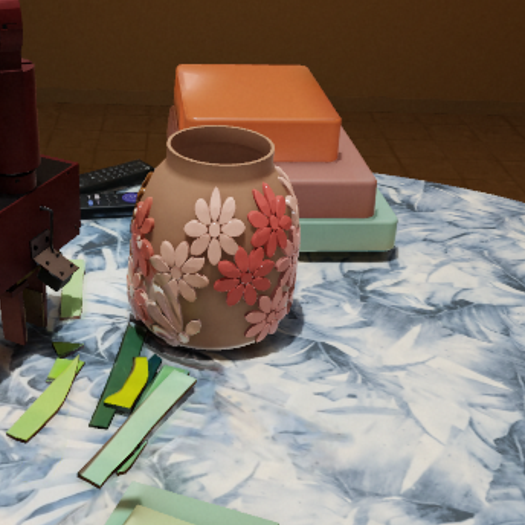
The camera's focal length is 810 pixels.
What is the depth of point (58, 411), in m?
0.699
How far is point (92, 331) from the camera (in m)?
0.801
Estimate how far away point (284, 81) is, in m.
1.009
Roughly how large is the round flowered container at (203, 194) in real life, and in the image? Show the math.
Real size: about 21.5 cm
Opposite edges: (207, 349), (222, 125)
Size in the image = sqrt((222 - 207)^2 + (349 - 125)^2) = 225 px
